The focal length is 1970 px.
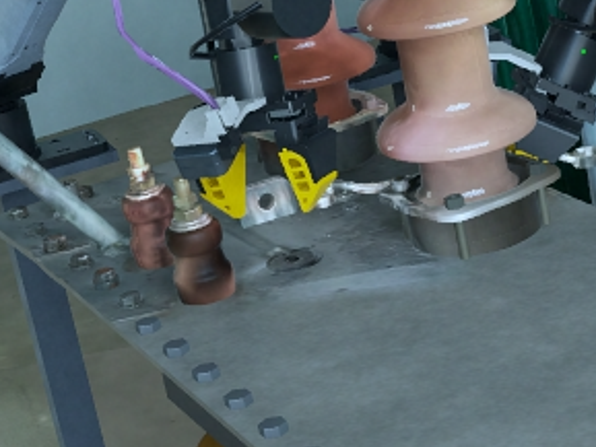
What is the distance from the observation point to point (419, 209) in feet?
5.26

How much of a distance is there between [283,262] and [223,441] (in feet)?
0.90

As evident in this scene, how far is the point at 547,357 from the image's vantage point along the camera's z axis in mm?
1396

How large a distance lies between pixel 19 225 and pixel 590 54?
0.58 meters

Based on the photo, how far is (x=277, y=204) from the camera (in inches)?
70.10

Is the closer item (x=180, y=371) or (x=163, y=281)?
(x=180, y=371)

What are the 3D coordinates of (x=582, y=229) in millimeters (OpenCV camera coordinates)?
(234, 5, 1615)

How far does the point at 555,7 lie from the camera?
8.482ft

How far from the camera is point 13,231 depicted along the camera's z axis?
1.89 metres

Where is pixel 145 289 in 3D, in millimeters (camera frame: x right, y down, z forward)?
(-129, 56, 1676)

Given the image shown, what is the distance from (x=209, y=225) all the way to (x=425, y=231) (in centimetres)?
17.8

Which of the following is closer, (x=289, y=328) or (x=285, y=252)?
(x=289, y=328)

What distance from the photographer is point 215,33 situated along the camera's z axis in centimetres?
153.5

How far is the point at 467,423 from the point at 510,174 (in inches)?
14.61

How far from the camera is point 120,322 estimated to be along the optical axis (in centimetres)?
161.6

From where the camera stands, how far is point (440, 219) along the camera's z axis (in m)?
1.58

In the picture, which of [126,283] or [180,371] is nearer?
[180,371]
